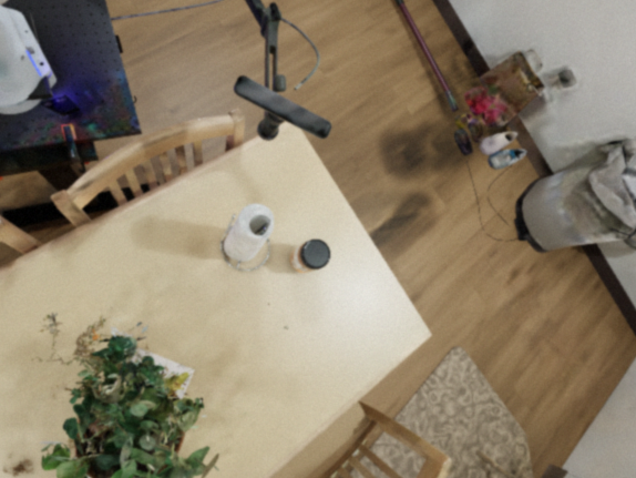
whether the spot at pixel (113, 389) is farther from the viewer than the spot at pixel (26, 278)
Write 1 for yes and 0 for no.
0
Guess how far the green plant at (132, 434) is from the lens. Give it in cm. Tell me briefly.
Roughly 79.9 centimetres.
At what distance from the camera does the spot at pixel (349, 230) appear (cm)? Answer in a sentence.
I'd estimate 118.6 centimetres.
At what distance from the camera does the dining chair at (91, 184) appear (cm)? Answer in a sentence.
I'd estimate 89.8 centimetres.
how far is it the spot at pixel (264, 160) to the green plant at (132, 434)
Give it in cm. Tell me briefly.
Straight line: 70.9 centimetres.
